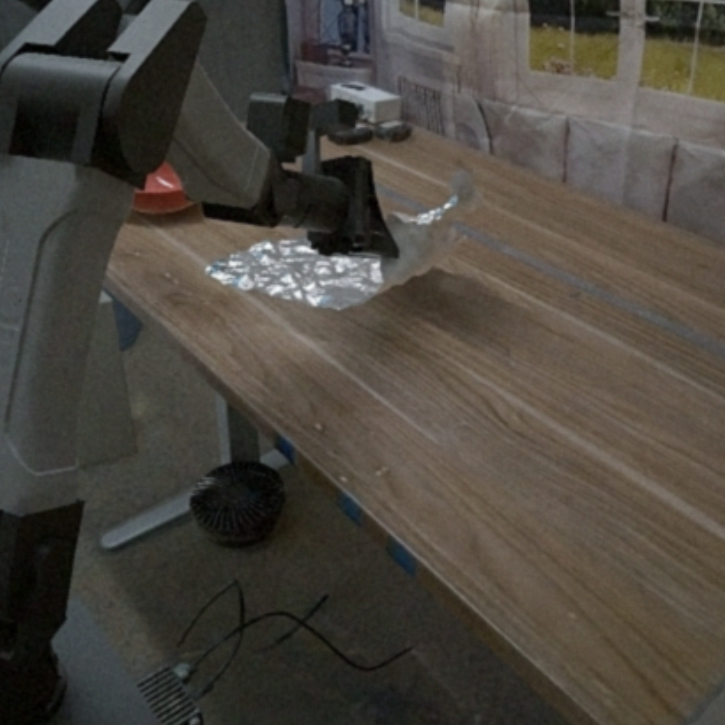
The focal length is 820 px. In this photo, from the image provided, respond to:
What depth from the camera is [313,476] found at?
75.3cm

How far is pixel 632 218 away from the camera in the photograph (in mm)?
1218

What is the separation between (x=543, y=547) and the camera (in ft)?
2.178

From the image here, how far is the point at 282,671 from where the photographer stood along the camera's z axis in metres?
1.535

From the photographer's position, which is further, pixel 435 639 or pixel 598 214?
pixel 435 639

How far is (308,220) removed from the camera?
0.809 m

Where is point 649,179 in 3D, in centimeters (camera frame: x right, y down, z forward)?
(43.5, -27.7, 122.0)

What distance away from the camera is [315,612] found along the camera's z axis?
64.76 inches

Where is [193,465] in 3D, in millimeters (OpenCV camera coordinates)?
(-409, 250, 2001)

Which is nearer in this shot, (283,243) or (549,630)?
(549,630)

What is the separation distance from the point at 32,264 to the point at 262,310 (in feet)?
1.709

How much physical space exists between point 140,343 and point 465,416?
1.816 metres

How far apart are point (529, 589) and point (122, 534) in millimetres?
1362

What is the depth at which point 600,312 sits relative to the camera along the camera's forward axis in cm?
98.1

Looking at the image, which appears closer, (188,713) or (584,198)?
(188,713)

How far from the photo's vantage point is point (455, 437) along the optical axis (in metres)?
0.778

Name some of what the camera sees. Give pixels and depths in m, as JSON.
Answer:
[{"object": "silver aluminum foil", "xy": [326, 282], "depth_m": 0.949}]

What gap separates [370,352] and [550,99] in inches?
25.07
